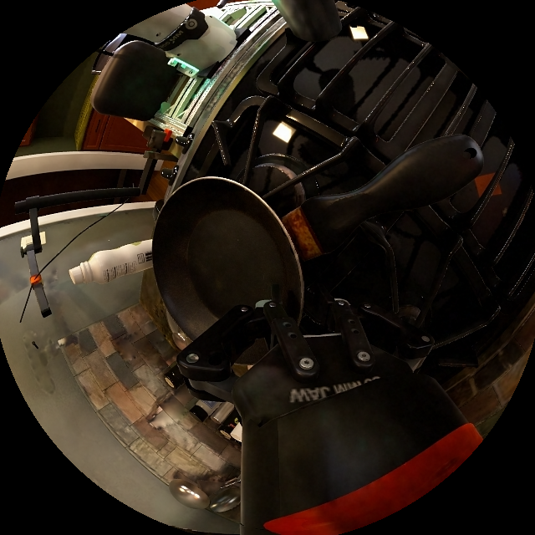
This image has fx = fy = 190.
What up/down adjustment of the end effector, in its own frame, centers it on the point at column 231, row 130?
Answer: up by 181mm
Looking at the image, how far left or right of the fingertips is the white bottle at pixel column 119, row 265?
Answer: left by 256mm
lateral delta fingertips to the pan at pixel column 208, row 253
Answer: left by 93mm
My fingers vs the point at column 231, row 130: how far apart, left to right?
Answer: left by 68mm
